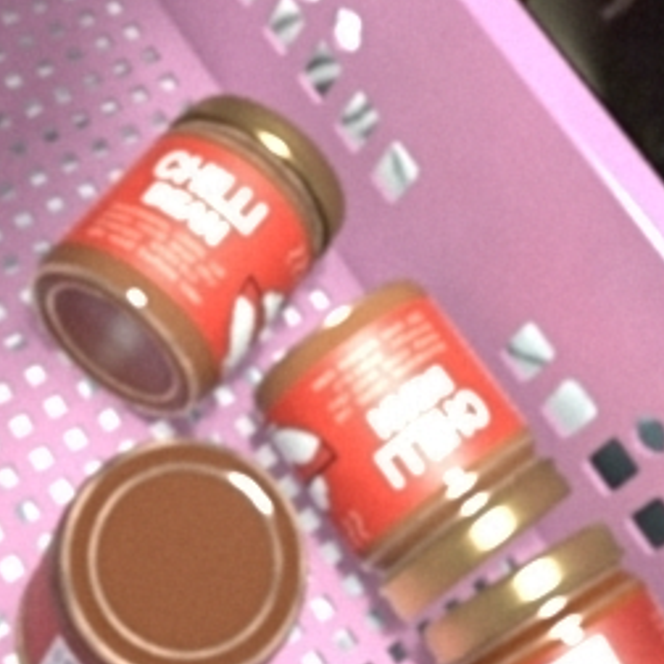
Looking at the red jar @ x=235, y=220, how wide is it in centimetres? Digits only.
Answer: 4.8
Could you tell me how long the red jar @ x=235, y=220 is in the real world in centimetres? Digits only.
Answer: 6.8
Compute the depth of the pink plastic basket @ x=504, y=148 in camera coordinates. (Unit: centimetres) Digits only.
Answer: 34.5
